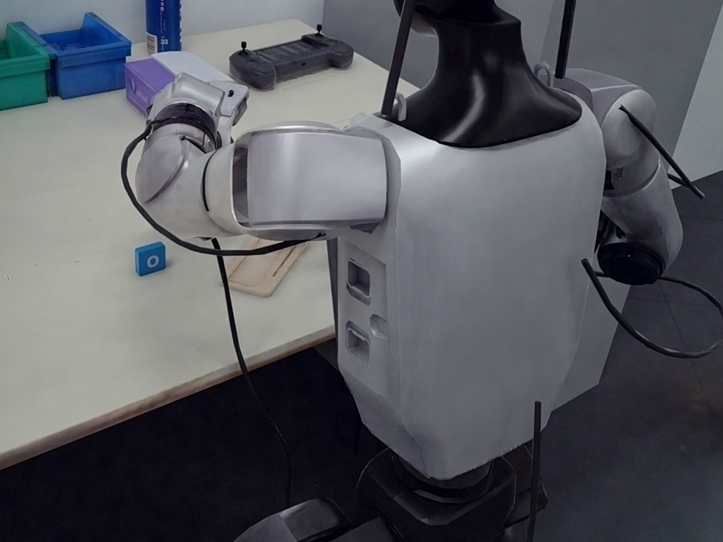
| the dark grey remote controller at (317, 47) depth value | 1.57 m. |
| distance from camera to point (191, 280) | 1.04 m. |
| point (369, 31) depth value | 1.72 m. |
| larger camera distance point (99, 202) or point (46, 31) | Point (46, 31). |
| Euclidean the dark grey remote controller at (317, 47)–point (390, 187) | 0.99 m. |
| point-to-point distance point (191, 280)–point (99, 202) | 0.20 m. |
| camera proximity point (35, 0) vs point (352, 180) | Point (352, 180). |
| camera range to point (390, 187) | 0.63 m. |
